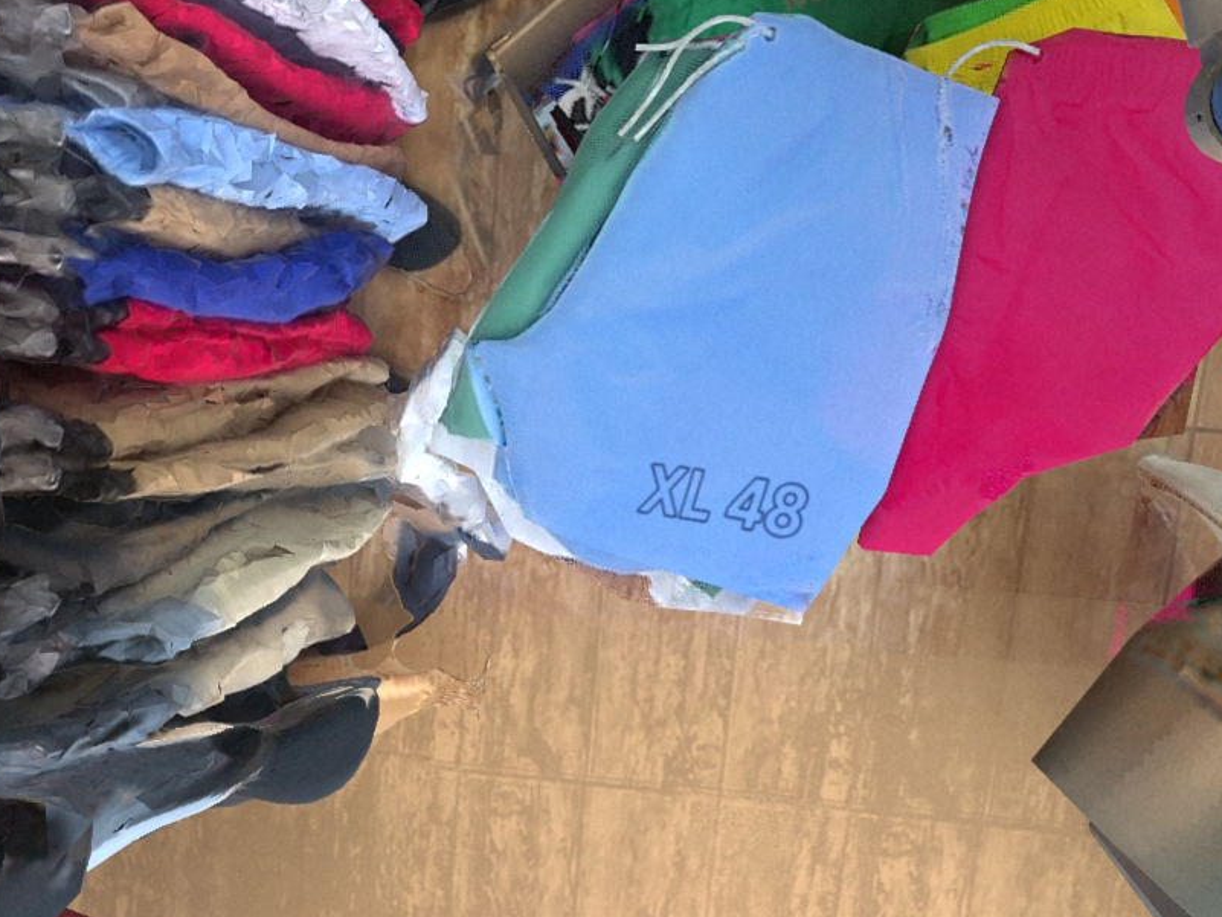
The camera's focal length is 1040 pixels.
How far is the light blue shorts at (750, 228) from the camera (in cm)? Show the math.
Actual size ≈ 43.7 cm
Edges: (630, 559), (824, 26)
Size in pixels = √((824 - 630)² + (559 - 26)²) = 567 px
Depth = focal length · actual size / size in pixels = 1040 · 43.7 / 567 = 80.2 cm
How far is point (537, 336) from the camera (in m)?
0.840
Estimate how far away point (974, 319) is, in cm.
82.5
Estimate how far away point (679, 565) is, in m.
0.860
